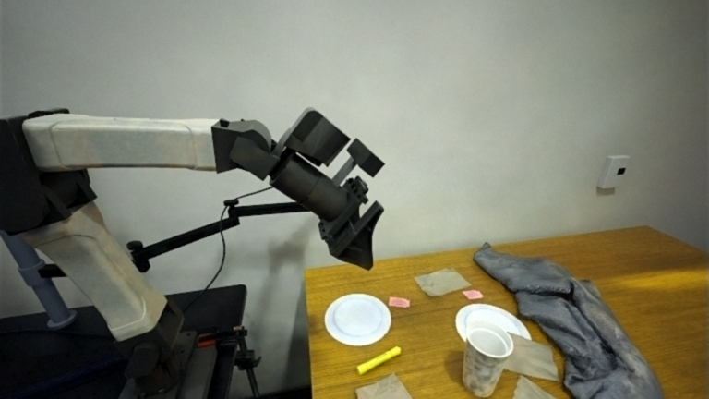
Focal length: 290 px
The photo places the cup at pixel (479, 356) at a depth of 57.5 cm.
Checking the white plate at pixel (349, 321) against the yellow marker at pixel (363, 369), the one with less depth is the yellow marker.
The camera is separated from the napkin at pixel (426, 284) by 95.5 cm.
